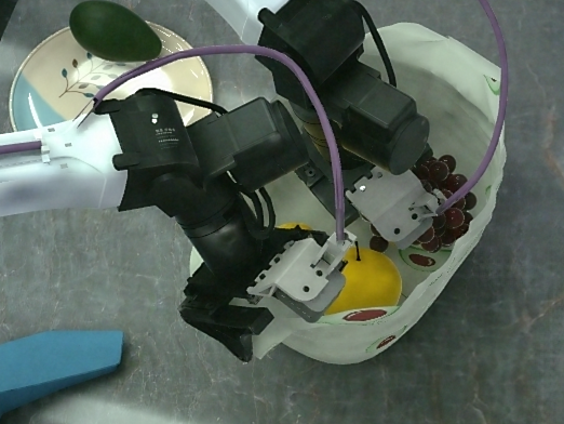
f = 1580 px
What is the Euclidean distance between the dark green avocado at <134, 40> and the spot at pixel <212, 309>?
0.41 m
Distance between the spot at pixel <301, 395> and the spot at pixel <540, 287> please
0.26 m
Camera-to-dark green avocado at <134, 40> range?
1.62 m
